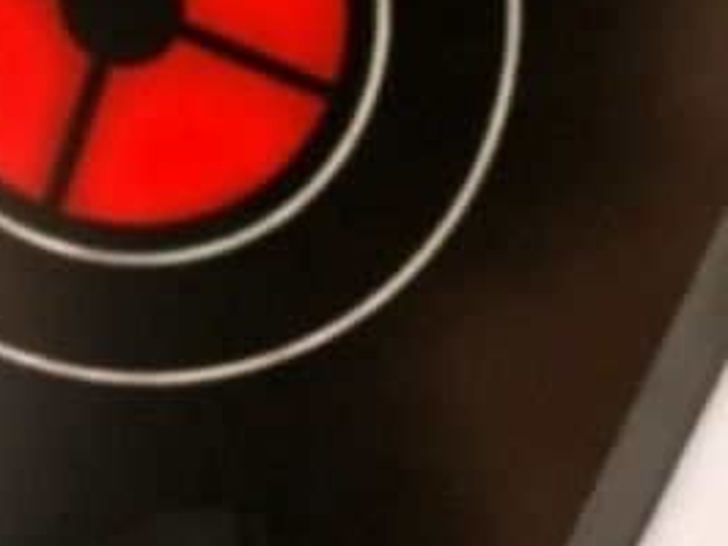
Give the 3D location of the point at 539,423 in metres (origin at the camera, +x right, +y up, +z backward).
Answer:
(0.022, -0.019, -0.217)

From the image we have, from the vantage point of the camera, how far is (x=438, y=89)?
0.21 metres

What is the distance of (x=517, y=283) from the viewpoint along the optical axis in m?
0.21

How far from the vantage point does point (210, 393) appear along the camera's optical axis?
0.721 ft

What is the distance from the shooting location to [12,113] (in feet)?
0.70

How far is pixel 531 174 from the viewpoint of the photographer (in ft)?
0.69

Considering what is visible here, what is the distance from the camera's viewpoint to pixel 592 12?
205 mm

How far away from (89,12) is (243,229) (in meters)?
0.03

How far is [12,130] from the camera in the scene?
0.21 metres

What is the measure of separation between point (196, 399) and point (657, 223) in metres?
0.06

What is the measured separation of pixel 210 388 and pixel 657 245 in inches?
2.25

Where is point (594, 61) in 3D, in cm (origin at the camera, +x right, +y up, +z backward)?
(2.7, 2.4, -20.6)

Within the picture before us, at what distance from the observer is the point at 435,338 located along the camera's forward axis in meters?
0.22

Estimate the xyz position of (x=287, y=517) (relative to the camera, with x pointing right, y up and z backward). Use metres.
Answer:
(-0.010, -0.031, -0.223)

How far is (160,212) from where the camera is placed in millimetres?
215
